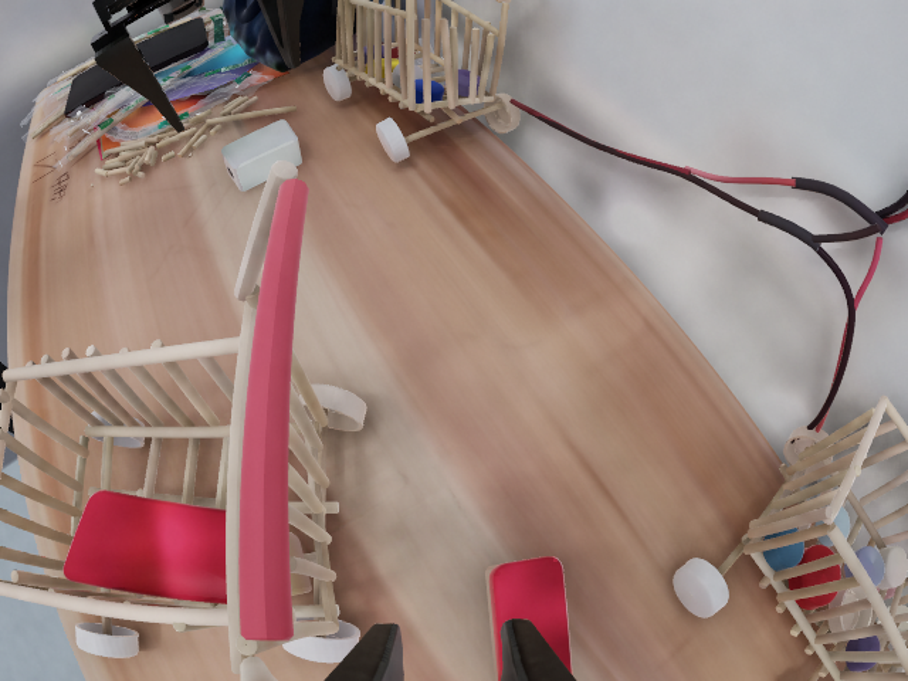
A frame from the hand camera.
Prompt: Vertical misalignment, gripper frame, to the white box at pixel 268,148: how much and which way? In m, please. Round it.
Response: 0.15 m up

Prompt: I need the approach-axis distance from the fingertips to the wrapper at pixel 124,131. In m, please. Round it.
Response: 0.26 m

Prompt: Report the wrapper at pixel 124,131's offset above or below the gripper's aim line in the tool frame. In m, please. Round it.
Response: 0.19 m up

